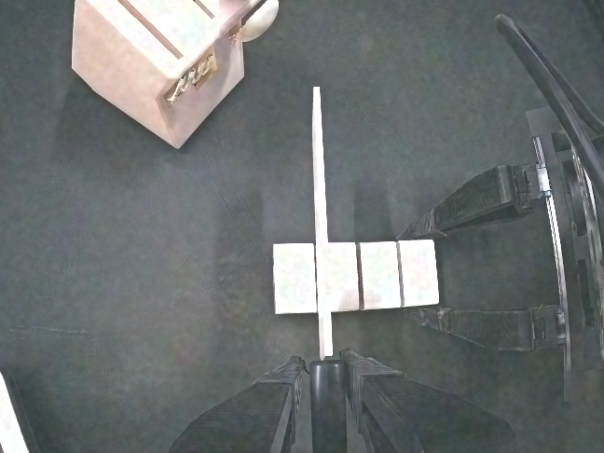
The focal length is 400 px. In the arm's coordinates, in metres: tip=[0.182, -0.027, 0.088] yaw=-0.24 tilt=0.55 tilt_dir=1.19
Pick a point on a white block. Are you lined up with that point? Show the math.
White block: pixel (301, 267)
Spot straight below the gripper: (300, 346)
Offset right in the image: about -0.001 m
Offset up in the image: about 0.044 m
Image right, in the arm's axes = (cos(yaw), sin(yaw)) = (cos(-0.24), sin(-0.24)) = (0.971, -0.238)
Image up, in the arm's axes = (-sin(yaw), cos(yaw)) = (0.238, 0.971)
Move = offset right * image right + offset up * image up = -0.001 * (0.971, -0.238) + 0.044 * (0.238, 0.971) = (0.010, 0.043) m
New position = tip + move = (0.182, -0.027) + (0.010, 0.043) = (0.192, 0.016) m
Distance to move = sqrt(0.010^2 + 0.043^2) = 0.044 m
Lined up (within 0.02 m)? 0.044 >= 0.02, so no
